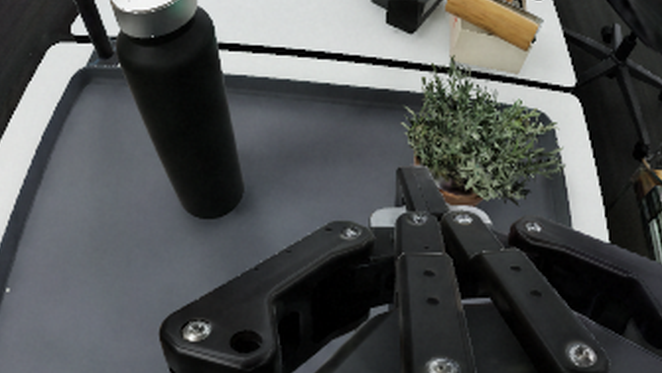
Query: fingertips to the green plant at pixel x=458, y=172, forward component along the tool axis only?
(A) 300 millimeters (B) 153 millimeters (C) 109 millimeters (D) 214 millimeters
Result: D
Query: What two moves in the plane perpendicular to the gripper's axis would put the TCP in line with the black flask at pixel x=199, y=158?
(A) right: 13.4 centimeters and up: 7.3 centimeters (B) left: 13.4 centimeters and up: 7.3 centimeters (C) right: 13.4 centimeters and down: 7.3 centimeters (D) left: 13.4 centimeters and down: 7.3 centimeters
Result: D
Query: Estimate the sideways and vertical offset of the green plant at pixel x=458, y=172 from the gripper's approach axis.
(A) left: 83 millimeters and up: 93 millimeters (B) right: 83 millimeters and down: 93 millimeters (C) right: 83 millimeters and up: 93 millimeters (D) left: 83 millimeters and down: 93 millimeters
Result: B
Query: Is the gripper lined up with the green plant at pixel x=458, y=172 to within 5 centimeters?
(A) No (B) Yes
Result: A
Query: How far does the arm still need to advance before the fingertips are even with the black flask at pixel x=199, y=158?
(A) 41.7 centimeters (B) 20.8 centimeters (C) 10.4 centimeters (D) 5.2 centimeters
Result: B
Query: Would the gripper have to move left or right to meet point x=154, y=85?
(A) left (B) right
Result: A
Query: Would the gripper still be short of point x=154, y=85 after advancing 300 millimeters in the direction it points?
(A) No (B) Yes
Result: A
